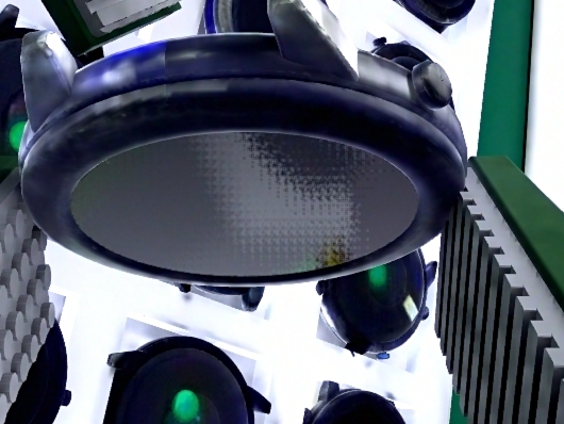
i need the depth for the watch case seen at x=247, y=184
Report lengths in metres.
0.094 m, roughly.
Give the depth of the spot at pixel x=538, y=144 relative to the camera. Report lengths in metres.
Approximately 0.452 m.
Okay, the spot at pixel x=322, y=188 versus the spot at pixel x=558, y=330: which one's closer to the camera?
The closer one is the spot at pixel x=558, y=330.
